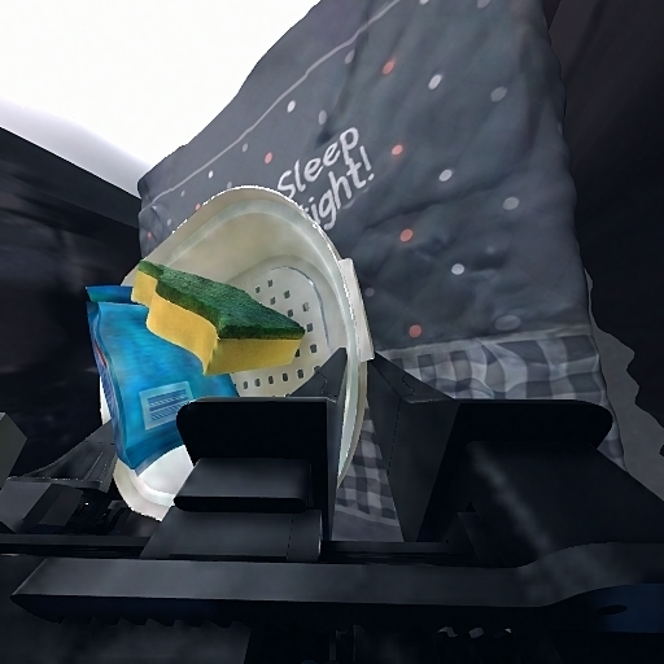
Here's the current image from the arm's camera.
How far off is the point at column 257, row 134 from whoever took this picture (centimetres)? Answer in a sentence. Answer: From the viewpoint of this photo, the point at column 257, row 134 is 22.9 centimetres away.
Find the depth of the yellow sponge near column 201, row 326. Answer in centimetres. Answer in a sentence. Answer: Looking through the camera, the yellow sponge near column 201, row 326 is about 10.7 centimetres away.
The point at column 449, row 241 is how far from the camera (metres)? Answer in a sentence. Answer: The depth of the point at column 449, row 241 is 0.140 metres.
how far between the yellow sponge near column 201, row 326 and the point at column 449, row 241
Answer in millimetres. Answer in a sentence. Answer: Measured in 3D, the distance from the yellow sponge near column 201, row 326 to the point at column 449, row 241 is 167 millimetres.
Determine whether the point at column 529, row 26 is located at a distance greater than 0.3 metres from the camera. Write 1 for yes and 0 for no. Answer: 0
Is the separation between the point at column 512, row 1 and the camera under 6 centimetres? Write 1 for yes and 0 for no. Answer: 0
